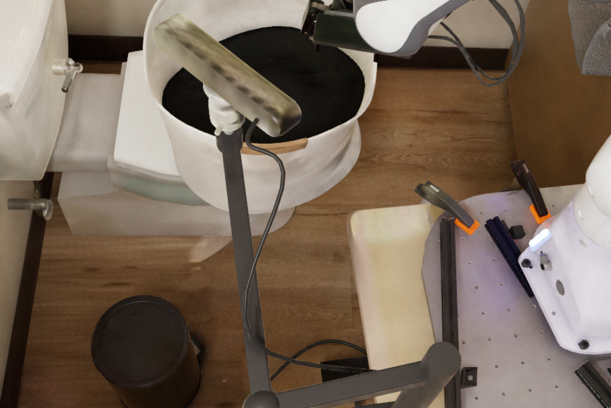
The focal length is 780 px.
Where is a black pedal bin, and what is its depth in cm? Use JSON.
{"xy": [140, 347], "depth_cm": 162.7}
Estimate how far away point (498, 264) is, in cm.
120.6
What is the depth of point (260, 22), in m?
1.60
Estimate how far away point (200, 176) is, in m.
1.52
